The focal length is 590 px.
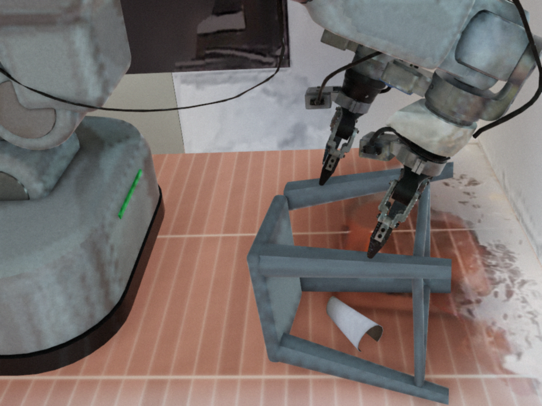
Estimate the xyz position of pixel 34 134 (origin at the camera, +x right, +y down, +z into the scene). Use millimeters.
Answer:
(-373, -108, 928)

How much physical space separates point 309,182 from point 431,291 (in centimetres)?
32.6

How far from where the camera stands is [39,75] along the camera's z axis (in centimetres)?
86.7

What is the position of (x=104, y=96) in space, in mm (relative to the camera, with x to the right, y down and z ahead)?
(-256, -164, 905)

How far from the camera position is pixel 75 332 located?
95.8 centimetres

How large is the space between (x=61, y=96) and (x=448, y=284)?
0.760 metres

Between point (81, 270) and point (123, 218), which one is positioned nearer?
point (81, 270)

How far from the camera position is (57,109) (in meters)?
0.903

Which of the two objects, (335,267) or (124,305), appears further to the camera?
(124,305)

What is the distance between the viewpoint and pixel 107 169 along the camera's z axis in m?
1.087

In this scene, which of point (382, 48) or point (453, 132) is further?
point (453, 132)

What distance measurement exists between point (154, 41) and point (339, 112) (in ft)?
2.278

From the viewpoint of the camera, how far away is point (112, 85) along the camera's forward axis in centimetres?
92.8

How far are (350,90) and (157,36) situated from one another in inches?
28.83

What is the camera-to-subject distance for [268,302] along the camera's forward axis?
0.937 meters

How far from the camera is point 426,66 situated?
61.2cm

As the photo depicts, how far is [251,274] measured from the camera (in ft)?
2.982
